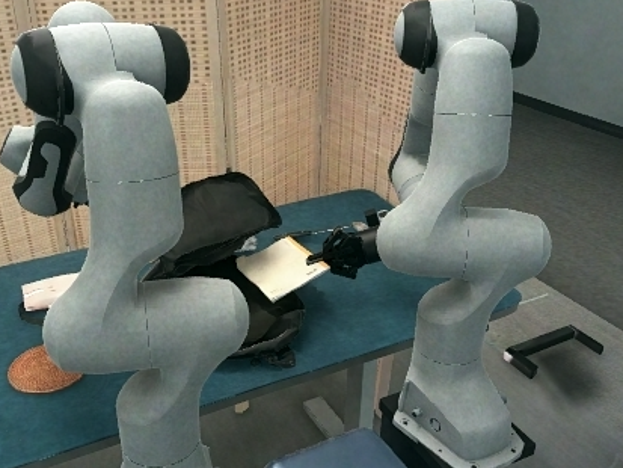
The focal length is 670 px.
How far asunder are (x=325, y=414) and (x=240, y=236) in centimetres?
98.0

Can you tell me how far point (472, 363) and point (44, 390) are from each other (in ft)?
2.544

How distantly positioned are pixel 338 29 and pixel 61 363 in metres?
1.546

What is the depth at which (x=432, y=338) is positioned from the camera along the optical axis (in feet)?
3.560

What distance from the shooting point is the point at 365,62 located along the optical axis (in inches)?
78.07

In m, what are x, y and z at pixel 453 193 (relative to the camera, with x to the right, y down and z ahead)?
(0.203, -0.058, 0.984)

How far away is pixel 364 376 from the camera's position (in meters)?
1.891

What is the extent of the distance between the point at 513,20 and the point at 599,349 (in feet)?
6.277

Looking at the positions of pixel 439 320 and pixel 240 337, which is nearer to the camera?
pixel 240 337

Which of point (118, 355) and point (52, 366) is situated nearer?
point (118, 355)

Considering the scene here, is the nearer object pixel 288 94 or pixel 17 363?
pixel 17 363

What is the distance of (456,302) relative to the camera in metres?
1.062

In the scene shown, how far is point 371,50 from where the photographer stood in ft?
6.392

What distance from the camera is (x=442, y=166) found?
39.09 inches

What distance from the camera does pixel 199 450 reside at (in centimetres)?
92.6

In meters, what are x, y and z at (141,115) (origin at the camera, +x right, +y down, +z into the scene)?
(-0.189, -0.131, 0.729)

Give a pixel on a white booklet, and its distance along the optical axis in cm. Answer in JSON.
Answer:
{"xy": [273, 274], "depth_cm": 147.0}

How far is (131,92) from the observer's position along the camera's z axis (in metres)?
0.730
